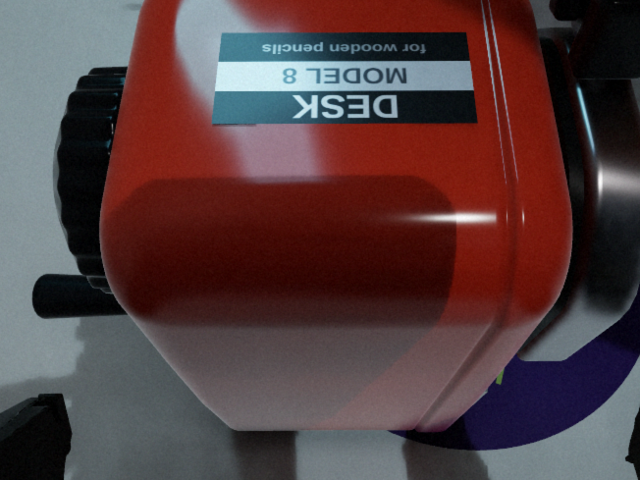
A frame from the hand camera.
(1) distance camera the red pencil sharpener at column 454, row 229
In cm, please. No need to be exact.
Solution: Close to 7cm.
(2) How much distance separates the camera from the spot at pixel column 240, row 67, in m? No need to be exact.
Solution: The depth is 0.08m.
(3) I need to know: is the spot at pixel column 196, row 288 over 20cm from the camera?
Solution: nope
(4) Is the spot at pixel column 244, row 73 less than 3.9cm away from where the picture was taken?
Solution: nope
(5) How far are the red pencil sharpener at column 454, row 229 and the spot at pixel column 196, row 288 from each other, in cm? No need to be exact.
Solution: Roughly 3cm.
